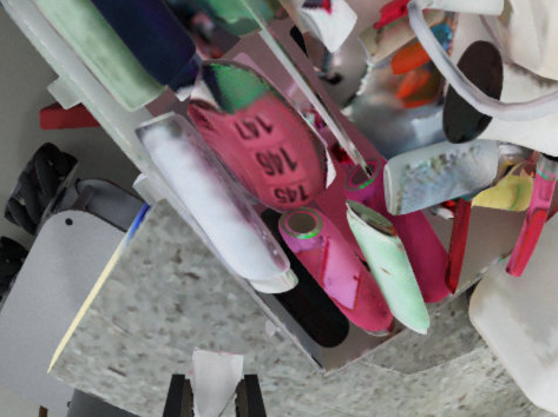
(1) Find the depth of the pink tape measure located at (299,173). Roughly is fine. Say it as you would aloud.
Solution: eleven centimetres
(2) Find the depth of the white cable located at (419,25). Roughly is fine. Say it as you would aloud.
Solution: eight centimetres
(3) Find the depth of the white strip located at (205,370). Roughly is fine. Say it as you would aloud.
Solution: thirteen centimetres
(4) Find the depth of the translucent container located at (478,157). Roughly is fine. Say it as you would aloud.
Solution: twelve centimetres
(5) Find the depth of the spot at (507,106). Roughly is fine. Say it as you would aloud.
Solution: seven centimetres
(6) Find the depth of the spot at (23,28). Roughly is fine. Say it as you would aloud.
Solution: ten centimetres
(7) The spot at (58,245) — depth? Roughly is fine. Say it as you would aloud.
Solution: sixty-five centimetres
